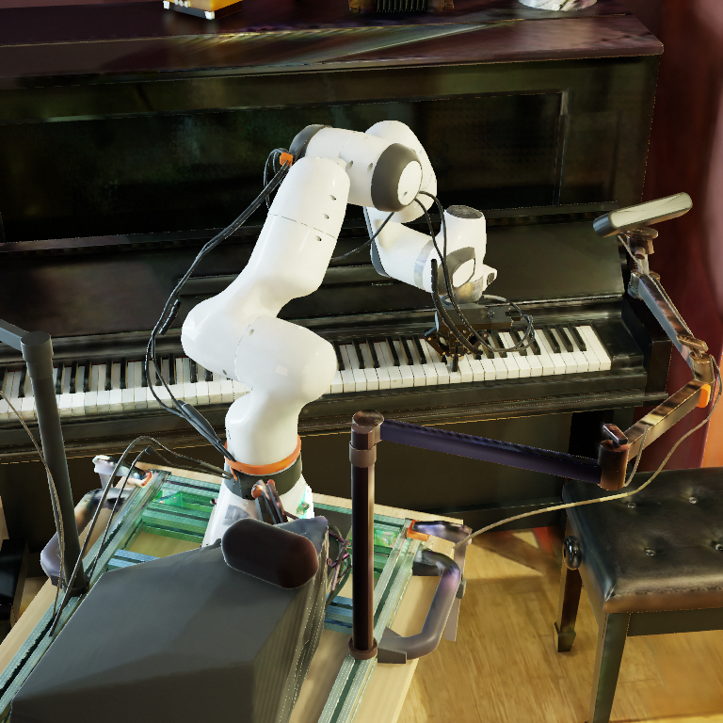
Tell me the distance between the piano at column 207, row 59 and the point at column 223, row 645. In metres, please. Roughly is fine. Use a full sentence. -> Taking depth into account, the piano at column 207, row 59 and the point at column 223, row 645 are 1.2 m apart.
Quick one: how much further out is the point at column 463, row 254 than the point at column 223, row 645, in metres? Roughly is fine. Use a full sentence. -> The offset in depth of the point at column 463, row 254 relative to the point at column 223, row 645 is 0.6 m.
How far is the point at column 423, row 234 located from the point at column 636, row 201, in metres? Roughly is fine. Use a full sentence. -> The Euclidean distance from the point at column 423, row 234 to the point at column 636, row 201 measures 0.6 m.
Need depth of the piano at column 207, row 59 from the camera. In metres, please. Roughly is fine. Use a full sentence. -> Relative to the camera, the piano at column 207, row 59 sits at a depth of 2.4 m.
Any idea how far the point at column 463, row 254 is from the point at column 223, row 17, in metres? Roughly is fine. Use a full sentence. -> The distance of the point at column 463, row 254 from the point at column 223, row 17 is about 0.8 m.
